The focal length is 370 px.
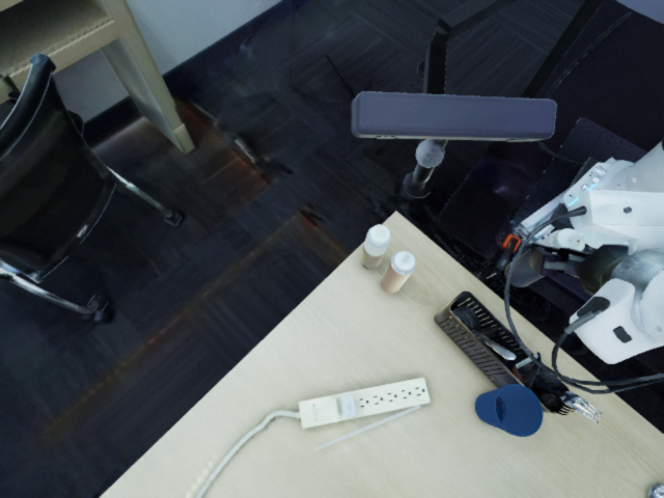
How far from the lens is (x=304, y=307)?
2.699 ft

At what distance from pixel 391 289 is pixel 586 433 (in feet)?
1.57

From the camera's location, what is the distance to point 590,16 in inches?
29.55

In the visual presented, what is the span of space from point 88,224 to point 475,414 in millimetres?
1195

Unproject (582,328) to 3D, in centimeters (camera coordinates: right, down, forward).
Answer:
(26.0, 8.2, 38.7)

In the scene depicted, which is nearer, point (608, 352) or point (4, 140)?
point (608, 352)

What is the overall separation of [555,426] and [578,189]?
50.3 cm

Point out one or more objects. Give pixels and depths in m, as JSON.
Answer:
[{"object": "fork", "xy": [571, 399], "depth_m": 0.660}, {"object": "chair", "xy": [63, 180], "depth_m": 1.008}, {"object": "dark blue cup", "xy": [502, 411], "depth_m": 0.751}, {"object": "white power cord", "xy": [200, 493], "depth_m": 0.678}, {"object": "white power strip", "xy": [330, 405], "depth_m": 0.719}, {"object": "white capped bottle", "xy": [366, 257], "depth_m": 0.803}]

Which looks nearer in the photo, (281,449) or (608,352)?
(608,352)

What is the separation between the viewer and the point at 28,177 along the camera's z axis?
0.90 metres

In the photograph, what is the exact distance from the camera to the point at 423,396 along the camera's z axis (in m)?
0.74

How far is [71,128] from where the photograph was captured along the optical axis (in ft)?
3.23

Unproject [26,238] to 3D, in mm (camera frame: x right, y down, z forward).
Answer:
(-803, -29, 981)

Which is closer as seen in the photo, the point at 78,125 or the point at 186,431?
the point at 186,431

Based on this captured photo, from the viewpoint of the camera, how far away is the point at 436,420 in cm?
74.9

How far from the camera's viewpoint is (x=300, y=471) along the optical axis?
0.70 metres

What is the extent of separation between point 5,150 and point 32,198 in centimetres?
25.1

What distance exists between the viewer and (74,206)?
42.37 inches
